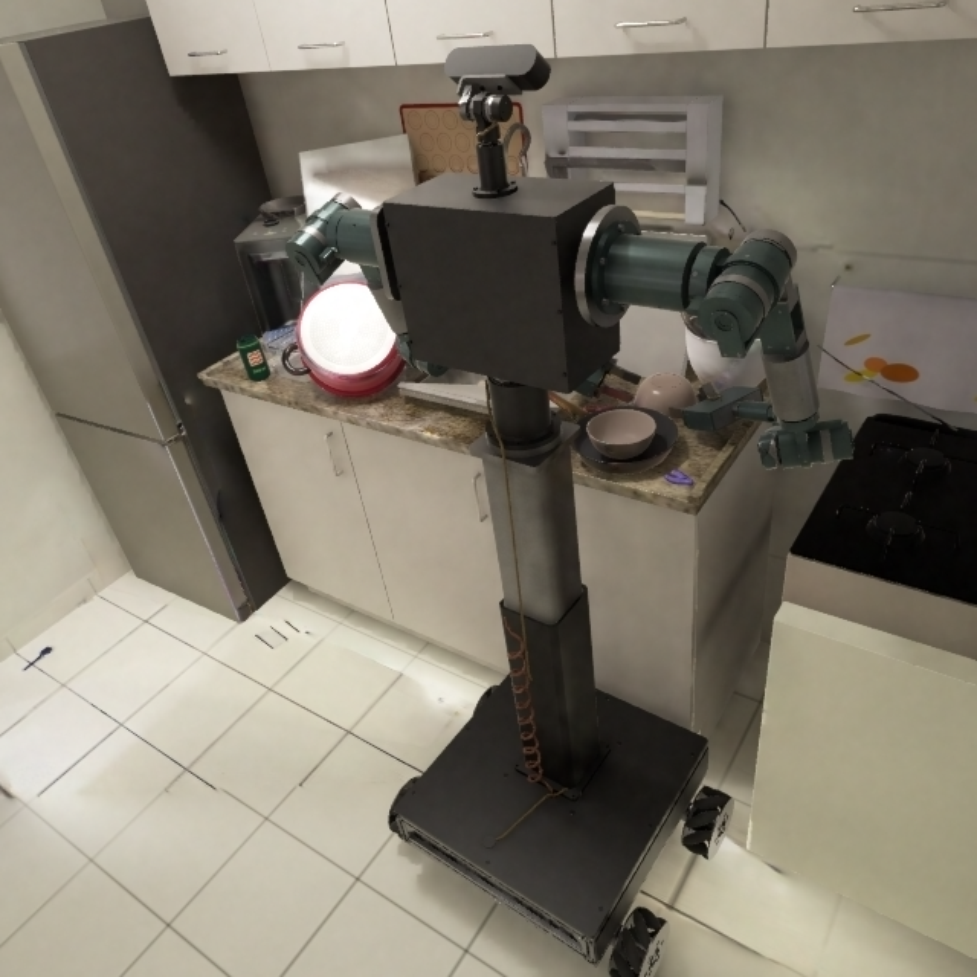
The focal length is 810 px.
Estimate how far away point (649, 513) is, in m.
1.735
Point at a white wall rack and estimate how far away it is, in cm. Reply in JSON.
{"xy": [704, 176], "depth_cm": 175.9}
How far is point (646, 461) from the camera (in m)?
1.671
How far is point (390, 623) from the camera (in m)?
2.793
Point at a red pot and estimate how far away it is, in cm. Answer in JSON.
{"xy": [350, 330], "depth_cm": 207.5}
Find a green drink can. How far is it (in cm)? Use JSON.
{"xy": [246, 350], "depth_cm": 225.1}
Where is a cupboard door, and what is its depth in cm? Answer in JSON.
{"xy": [283, 469], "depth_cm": 250.0}
